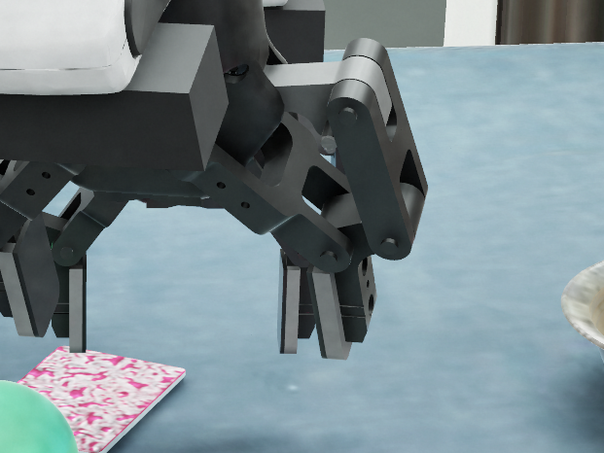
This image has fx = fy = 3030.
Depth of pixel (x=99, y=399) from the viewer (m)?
About 1.23 m.
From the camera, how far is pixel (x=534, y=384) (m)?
It's roughly 1.27 m from the lens.
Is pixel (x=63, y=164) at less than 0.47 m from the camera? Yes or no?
No
